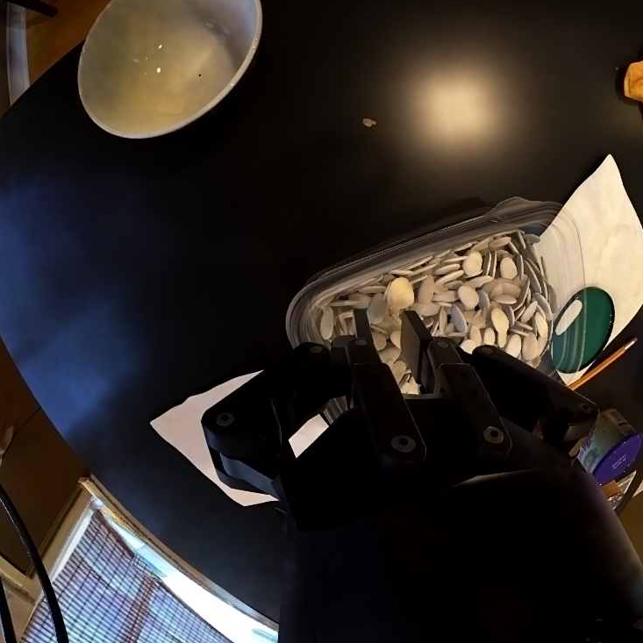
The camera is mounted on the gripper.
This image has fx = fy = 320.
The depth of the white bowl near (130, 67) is fourteen centimetres.
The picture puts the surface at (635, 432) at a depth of twenty-three centimetres.
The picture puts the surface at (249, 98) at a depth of eighteen centimetres.
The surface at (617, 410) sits twenty-nine centimetres from the camera.
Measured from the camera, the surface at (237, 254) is twenty-two centimetres away.
